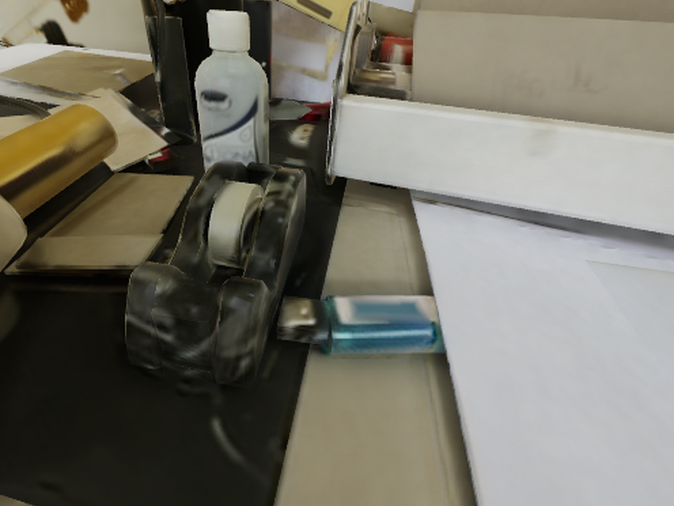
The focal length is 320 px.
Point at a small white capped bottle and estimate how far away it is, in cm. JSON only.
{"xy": [222, 89], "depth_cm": 16.9}
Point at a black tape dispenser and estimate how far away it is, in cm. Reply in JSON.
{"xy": [194, 316], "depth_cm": 9.7}
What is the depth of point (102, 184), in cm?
21.8
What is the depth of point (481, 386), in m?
0.099
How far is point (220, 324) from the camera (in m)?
0.100
